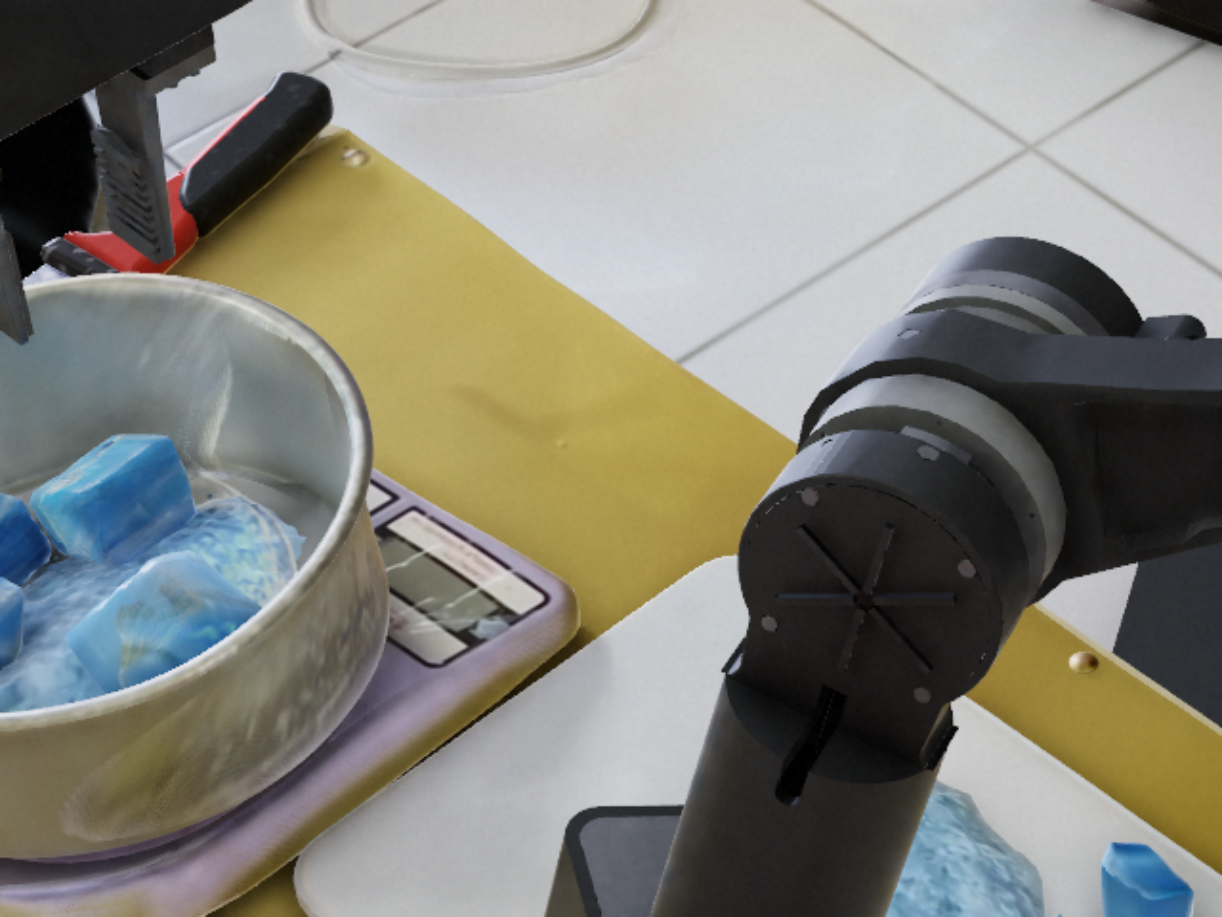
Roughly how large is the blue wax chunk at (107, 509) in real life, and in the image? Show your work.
True span: about 4.9 cm
Edge pixels: (55, 546), (179, 459)
Apparent span = sqrt((179 - 55)^2 + (546 - 459)^2) = 151 px
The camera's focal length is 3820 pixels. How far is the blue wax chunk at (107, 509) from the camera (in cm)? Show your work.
Depth = focal length * true span / apparent span = 3820 * 4.9 / 151 = 124.0 cm
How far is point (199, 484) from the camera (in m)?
1.258
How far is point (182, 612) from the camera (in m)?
1.141
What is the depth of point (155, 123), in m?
1.121
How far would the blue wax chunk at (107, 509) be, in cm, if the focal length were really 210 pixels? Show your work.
Depth = focal length * true span / apparent span = 210 * 4.9 / 151 = 6.8 cm
